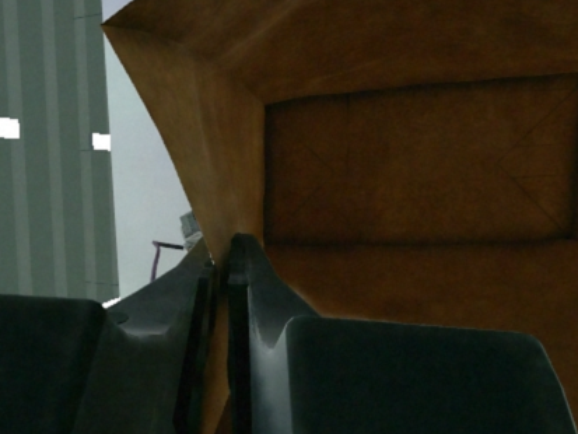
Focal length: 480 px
Q1. Give me the range from the camera to the spot at (207, 238).
1) 2.2 inches
2) 1.2 inches
3) 4.3 inches
4) 0.6 inches
A1. 3) 4.3 inches

Q2. Which has more distance from the camera: the spot at (501, 220) or the spot at (406, 370)?
1) the spot at (406, 370)
2) the spot at (501, 220)
A2. 2) the spot at (501, 220)

Q3. Please compute the straight-line distance between the spot at (406, 370) and the spot at (501, 220).
1) 15.3 inches
2) 8.7 inches
A3. 1) 15.3 inches

